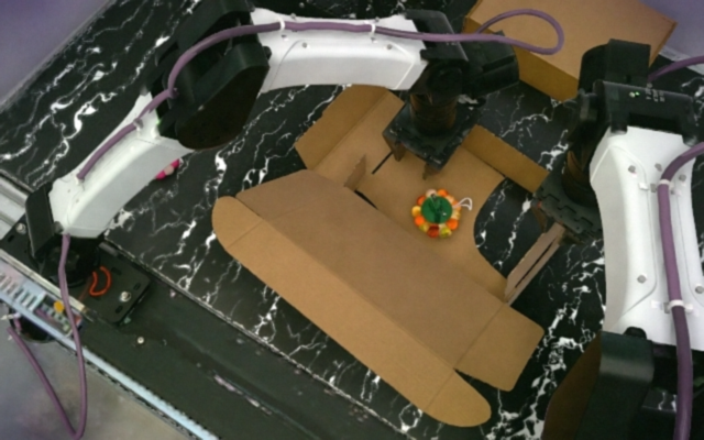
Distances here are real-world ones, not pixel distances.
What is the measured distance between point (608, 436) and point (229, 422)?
20.72 inches

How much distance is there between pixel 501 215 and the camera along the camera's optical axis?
935mm

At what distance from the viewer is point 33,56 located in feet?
3.492

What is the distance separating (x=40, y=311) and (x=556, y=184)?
0.655 meters

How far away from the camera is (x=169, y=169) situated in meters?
0.941

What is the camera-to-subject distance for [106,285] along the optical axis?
2.798ft

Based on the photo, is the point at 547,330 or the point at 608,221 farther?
the point at 547,330

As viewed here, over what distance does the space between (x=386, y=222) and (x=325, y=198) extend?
0.280 ft

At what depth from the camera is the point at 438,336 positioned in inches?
27.52

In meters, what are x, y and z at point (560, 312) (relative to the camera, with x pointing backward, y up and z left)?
(-0.879, -0.122, -0.273)

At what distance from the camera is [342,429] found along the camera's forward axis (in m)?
0.812

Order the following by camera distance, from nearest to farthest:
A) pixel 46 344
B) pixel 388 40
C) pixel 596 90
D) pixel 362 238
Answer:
pixel 596 90, pixel 388 40, pixel 362 238, pixel 46 344

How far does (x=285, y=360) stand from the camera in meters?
0.847

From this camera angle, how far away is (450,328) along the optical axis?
0.721m

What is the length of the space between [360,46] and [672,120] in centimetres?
28.4

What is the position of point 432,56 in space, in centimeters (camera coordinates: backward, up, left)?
(-66.8, 16.2, -8.0)

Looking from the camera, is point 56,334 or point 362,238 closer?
point 362,238

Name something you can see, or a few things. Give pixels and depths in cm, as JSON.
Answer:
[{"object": "open brown cardboard box", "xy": [282, 233], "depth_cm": 72.3}]
